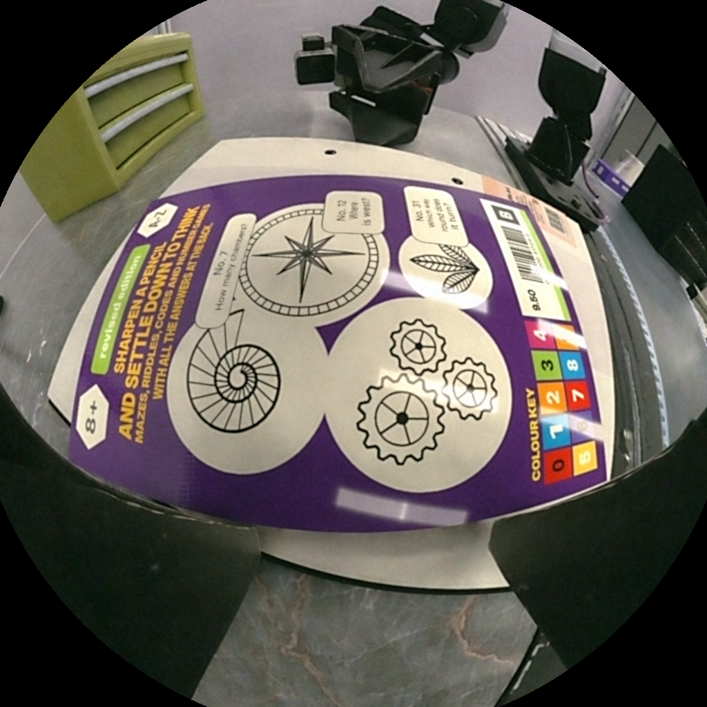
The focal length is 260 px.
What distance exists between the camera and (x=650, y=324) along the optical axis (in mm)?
130

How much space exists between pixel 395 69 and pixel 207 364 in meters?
0.221

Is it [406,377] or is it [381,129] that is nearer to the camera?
[406,377]

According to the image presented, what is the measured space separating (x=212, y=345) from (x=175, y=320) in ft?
0.062

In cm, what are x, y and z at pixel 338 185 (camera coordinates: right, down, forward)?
(-0.6, -6.9, 9.4)

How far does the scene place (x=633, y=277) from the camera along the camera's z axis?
0.156 meters

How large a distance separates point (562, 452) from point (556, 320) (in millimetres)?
47

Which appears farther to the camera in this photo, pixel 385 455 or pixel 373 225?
pixel 373 225

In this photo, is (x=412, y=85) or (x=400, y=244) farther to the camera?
(x=412, y=85)

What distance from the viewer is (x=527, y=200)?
0.451 feet

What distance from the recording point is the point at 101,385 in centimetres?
6.2

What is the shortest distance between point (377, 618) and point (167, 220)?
0.183 meters

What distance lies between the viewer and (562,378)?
6.7 centimetres

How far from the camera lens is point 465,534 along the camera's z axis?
2.80 inches

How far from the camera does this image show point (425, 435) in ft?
0.201

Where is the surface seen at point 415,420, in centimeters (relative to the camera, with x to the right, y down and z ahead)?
(1.5, 1.6, 6.3)

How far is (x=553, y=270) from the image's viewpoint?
8.4 centimetres
